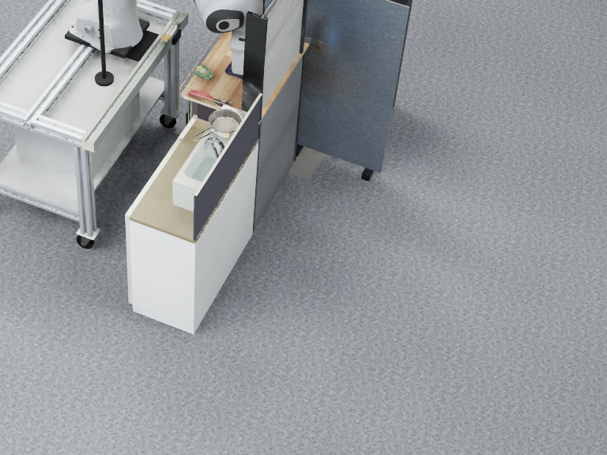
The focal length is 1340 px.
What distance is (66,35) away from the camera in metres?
4.06

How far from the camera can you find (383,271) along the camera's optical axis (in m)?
4.22

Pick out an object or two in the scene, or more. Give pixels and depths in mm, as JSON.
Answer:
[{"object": "white cupboard", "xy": [136, 201], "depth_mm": 3764}, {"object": "silver metal vessel", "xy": [220, 127], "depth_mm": 3843}]

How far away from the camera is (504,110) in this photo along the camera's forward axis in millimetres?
4750

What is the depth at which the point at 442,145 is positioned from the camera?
181.52 inches

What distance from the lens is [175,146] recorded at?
391.5cm

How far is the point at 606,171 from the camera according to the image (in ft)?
15.04

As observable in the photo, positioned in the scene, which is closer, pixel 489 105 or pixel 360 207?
pixel 360 207

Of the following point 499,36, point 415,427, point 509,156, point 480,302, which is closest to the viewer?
point 415,427

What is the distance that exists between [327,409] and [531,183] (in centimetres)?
117.4

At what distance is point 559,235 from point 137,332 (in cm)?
141.7

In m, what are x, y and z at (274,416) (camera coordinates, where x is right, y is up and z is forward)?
(-0.083, -0.544, 3.839)

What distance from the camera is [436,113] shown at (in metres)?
4.71

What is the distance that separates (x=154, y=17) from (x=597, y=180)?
5.229 feet

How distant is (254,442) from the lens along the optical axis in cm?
377.7

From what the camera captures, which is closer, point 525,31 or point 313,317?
point 313,317

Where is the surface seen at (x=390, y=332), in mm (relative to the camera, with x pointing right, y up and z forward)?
(263, -321, 4066)

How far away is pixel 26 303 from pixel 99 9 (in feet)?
3.02
